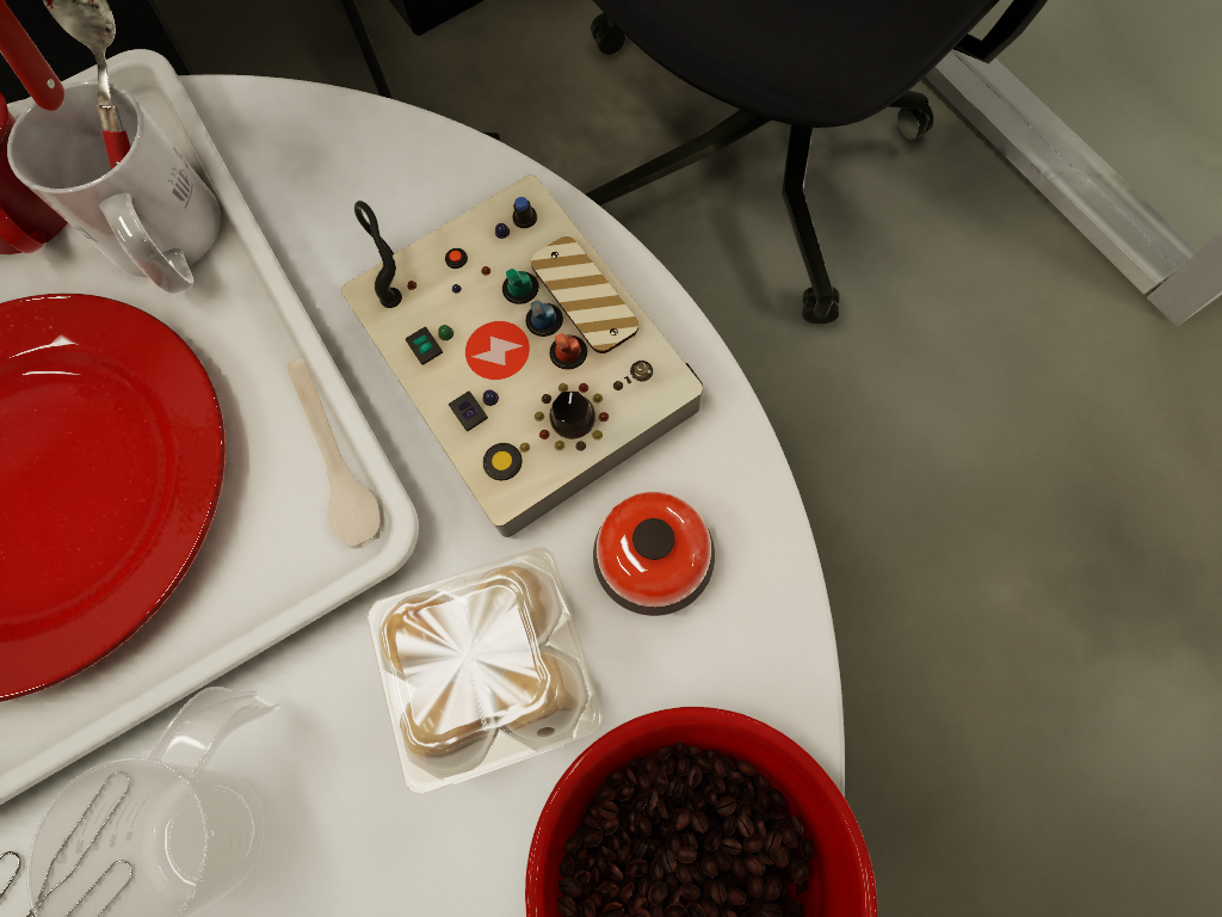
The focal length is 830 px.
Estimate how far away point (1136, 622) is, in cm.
116.8
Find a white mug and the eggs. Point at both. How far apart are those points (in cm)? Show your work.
White mug: pixel (61, 162), depth ≈ 53.0 cm
Eggs: pixel (516, 675), depth ≈ 40.7 cm
Offset across the image ≈ 42.4 cm
Depth offset = 53.0 - 40.7 = 12.3 cm
Total distance = √(offset across the image² + depth offset²) = √(42.4² + 12.3²) = 44.1 cm
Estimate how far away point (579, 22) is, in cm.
156.9
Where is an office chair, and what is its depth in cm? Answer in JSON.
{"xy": [736, 49], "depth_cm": 93.6}
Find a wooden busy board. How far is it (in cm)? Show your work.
Pixel: (494, 302)
Edges: (421, 414), (620, 282)
Apparent size = √((620 - 421)² + (414 - 282)²) = 239 px
True size ≈ 14.8 cm
Depth = focal length × true size / apparent size = 830 × 14.8 / 239 = 51.4 cm
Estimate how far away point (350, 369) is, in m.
0.543
